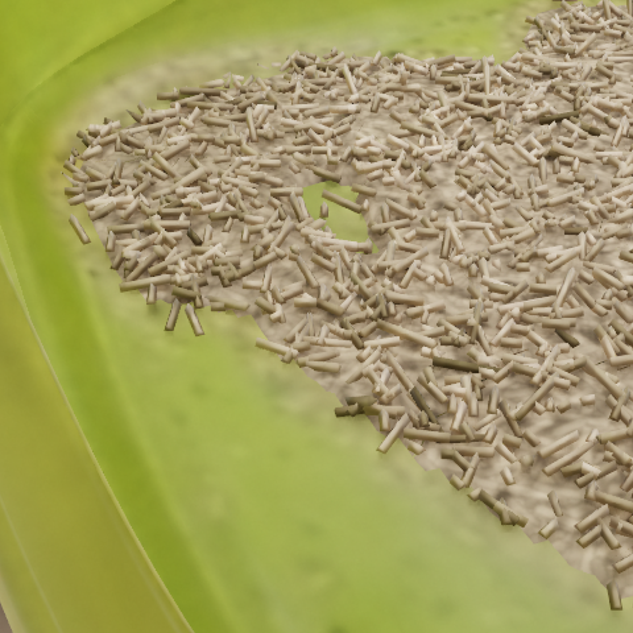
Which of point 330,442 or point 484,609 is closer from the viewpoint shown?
point 484,609

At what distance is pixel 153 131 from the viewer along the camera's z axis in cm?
27.6

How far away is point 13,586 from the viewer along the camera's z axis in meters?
0.093

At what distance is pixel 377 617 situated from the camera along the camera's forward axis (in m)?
0.178

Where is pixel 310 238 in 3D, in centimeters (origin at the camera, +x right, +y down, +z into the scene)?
(-0.1, -1.6, 23.8)

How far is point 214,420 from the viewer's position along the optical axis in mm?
209

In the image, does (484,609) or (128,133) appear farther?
(128,133)

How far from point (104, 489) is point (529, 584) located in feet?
0.333

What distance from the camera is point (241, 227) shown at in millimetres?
247

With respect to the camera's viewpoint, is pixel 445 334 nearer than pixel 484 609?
No

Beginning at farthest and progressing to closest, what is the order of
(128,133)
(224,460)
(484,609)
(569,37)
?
(569,37)
(128,133)
(224,460)
(484,609)

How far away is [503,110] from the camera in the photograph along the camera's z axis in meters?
0.275

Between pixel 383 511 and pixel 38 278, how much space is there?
0.085 metres

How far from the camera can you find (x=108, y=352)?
0.220 m

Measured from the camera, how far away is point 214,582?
0.594 ft

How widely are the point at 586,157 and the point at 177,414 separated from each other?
115mm

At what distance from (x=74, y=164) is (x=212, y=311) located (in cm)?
6.2

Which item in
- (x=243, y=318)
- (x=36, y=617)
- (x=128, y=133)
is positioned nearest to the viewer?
(x=36, y=617)

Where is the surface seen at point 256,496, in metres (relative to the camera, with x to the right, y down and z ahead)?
(-0.010, 0.031, 0.195)

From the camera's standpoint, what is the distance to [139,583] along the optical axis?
9.1 centimetres

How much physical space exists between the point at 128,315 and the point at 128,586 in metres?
0.142

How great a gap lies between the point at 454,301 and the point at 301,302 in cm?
3.1

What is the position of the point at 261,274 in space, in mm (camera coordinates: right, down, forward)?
(-11, -9, 236)
